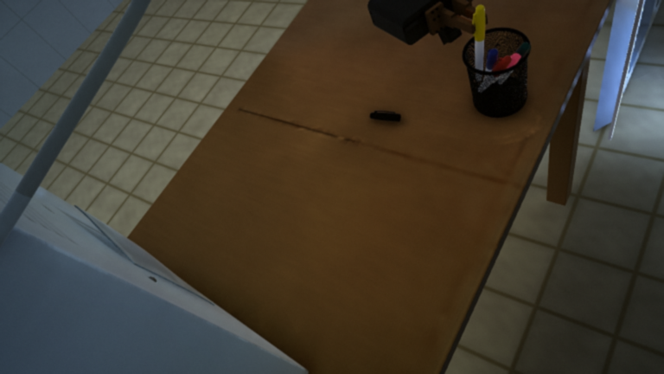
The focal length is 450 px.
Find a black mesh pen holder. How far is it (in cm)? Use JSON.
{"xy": [488, 105], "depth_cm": 71.2}
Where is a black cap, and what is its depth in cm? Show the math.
Pixel: (386, 115)
Opposite edges: (370, 114), (400, 117)
Size in the image = √((400 − 370)² + (117 − 114)²) = 30 px
Physical size ≈ 5.3 cm
Depth = focal length × physical size / size in the image = 450 × 5.3 / 30 = 79.5 cm
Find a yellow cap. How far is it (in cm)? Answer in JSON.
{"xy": [479, 30], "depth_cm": 59.3}
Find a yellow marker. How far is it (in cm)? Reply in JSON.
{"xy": [480, 65], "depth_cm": 65.1}
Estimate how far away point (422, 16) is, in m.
0.624
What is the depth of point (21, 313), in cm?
25.5
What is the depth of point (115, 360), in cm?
31.8
